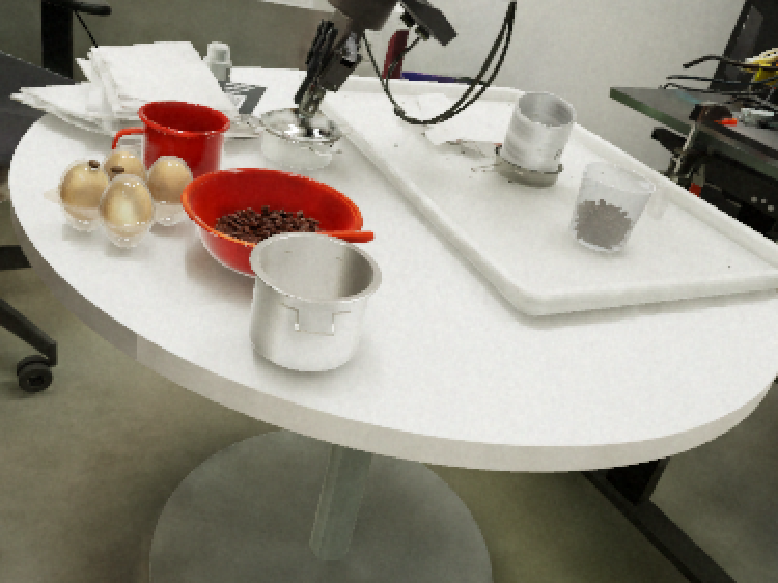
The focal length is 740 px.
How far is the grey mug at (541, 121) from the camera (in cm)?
102.5
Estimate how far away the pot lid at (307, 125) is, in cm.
92.8
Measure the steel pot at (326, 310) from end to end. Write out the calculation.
Physical span ≈ 11.5 cm
Opposite edges: (315, 232), (315, 370)
Apparent span = 370 - 232 = 138 px
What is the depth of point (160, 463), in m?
1.377
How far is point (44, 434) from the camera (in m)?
1.377
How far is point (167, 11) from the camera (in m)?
2.457
